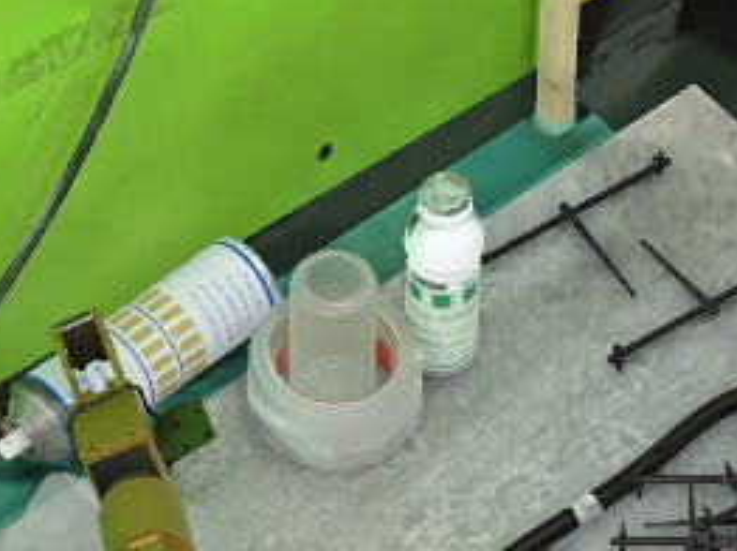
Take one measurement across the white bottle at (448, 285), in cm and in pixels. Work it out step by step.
Actual size ≈ 4.2 cm
Endpoints: (408, 285), (477, 285)
Size in the image = 477 − 408 = 69 px
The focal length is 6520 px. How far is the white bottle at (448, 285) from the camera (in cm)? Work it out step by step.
Distance = focal length × actual size ÷ size in the image = 6520 × 4.2 ÷ 69 = 396.9 cm
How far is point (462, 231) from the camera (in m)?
3.926
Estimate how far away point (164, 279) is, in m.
4.020
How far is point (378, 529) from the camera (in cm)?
394.5
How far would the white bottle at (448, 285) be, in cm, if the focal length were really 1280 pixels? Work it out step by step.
Distance = focal length × actual size ÷ size in the image = 1280 × 4.2 ÷ 69 = 77.9 cm
